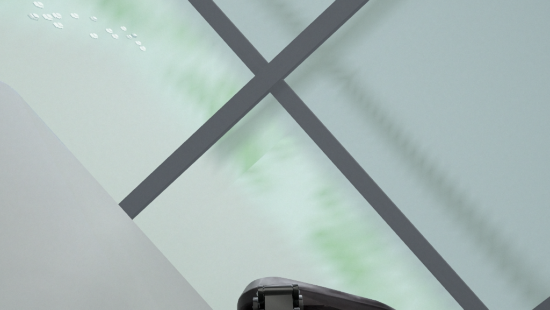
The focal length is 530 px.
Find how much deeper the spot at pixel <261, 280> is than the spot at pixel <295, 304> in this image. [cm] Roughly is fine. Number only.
23
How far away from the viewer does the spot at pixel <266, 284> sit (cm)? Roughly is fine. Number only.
47
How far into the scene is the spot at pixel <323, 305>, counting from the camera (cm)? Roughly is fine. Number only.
47
